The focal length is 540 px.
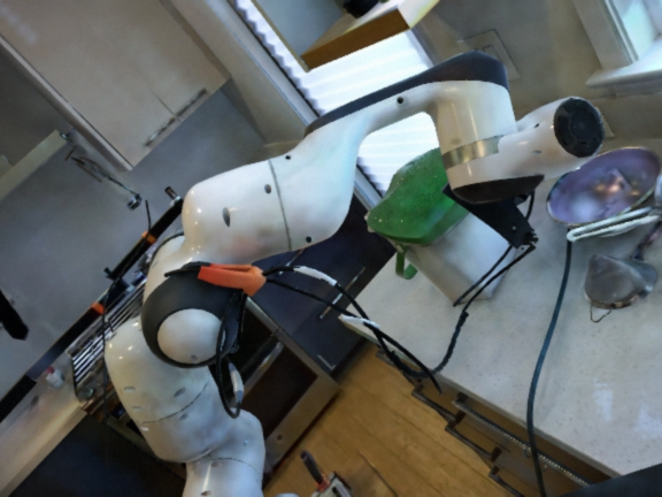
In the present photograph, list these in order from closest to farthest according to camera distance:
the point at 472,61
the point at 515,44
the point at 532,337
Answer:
the point at 472,61 < the point at 532,337 < the point at 515,44

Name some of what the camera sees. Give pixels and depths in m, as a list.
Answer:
- small strainer [602, 283]: 0.827 m

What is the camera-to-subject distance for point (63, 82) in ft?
7.363

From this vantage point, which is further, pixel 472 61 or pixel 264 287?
pixel 264 287

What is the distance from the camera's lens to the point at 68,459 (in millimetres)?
2118

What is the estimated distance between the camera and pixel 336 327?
262.0 cm

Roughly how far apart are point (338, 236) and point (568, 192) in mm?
1596

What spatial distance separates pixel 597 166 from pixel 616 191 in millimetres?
59

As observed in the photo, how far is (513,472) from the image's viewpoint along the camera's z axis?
1.359 m

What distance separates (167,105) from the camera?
2.443 metres

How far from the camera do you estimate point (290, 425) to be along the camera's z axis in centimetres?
247.9

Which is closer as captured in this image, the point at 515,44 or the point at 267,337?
the point at 515,44

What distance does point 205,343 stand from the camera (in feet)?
1.839

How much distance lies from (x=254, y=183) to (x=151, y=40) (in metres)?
2.116

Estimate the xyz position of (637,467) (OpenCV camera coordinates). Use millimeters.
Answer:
(367, 263, 646)

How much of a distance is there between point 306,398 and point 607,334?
1.867 meters

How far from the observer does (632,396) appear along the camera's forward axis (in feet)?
2.340

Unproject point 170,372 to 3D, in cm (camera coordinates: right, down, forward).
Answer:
(-19.1, 14.7, 64.0)
